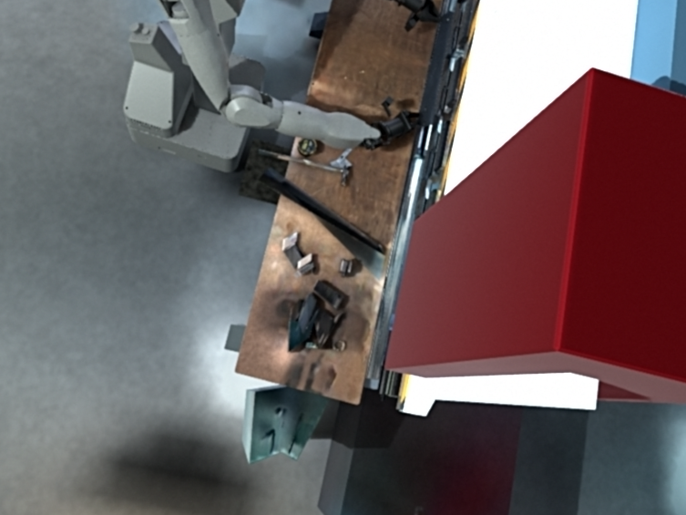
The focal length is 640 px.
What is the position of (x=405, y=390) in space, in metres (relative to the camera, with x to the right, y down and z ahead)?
(0.163, 0.343, 1.656)

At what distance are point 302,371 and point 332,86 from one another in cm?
97.5

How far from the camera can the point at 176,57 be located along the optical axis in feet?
8.471

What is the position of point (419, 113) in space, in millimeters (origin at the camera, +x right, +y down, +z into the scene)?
(264, -497, 2166)

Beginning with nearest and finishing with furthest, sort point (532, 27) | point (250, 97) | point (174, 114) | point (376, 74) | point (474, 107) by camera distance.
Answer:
point (532, 27) → point (474, 107) → point (250, 97) → point (376, 74) → point (174, 114)

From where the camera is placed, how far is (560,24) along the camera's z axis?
1210mm

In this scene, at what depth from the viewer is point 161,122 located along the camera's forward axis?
2.659 m

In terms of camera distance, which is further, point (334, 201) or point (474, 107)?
point (334, 201)

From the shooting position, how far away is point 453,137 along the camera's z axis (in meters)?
1.819

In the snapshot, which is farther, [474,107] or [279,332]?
[279,332]

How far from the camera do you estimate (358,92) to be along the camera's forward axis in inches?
87.02

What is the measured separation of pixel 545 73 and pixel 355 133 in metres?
0.878

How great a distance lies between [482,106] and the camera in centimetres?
160.3

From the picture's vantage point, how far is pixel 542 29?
1.303 metres

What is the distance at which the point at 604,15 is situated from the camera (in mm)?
1029

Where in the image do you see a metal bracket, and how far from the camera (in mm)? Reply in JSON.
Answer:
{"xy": [294, 257], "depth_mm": 2048}

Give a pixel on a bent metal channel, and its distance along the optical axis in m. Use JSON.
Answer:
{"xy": [347, 232], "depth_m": 2.094}

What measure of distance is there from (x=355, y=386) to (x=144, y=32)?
5.045ft

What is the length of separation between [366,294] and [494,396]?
1000 mm
